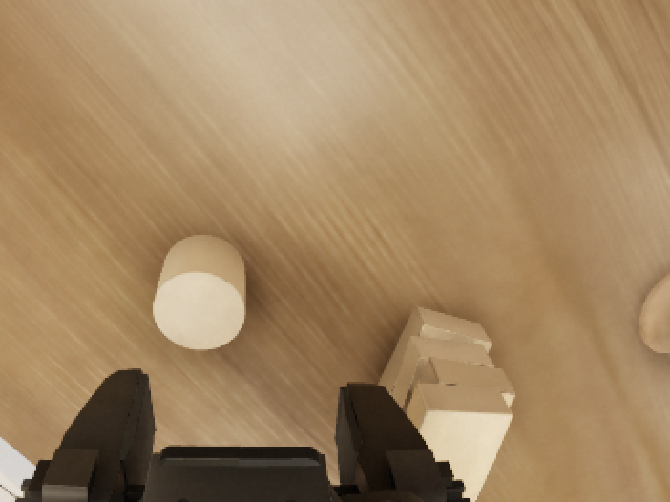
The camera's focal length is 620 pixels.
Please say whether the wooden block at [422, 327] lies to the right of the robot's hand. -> Yes.
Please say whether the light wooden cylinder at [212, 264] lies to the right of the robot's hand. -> No.
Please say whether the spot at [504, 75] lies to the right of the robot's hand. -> Yes.
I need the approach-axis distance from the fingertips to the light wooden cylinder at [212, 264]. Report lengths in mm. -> 40
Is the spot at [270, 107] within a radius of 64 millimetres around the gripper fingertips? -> No.
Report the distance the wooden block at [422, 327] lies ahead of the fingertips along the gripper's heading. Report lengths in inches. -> 1.9
